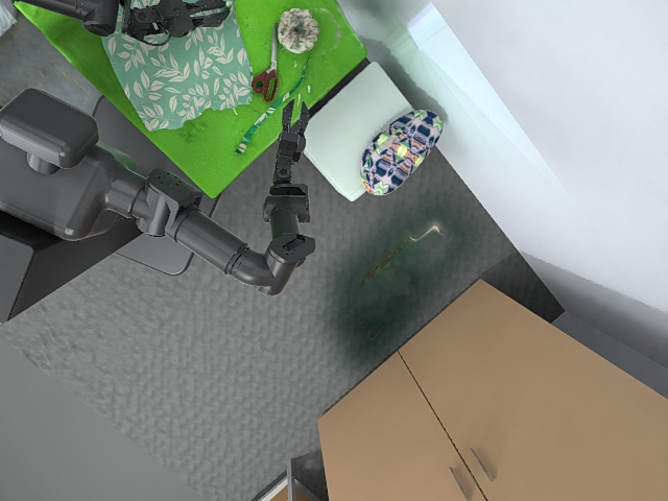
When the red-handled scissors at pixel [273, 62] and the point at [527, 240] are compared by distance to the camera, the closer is the red-handled scissors at pixel [273, 62].
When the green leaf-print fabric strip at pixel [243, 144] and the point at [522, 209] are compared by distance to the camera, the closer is the green leaf-print fabric strip at pixel [243, 144].
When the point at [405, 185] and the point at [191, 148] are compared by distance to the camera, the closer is the point at [191, 148].
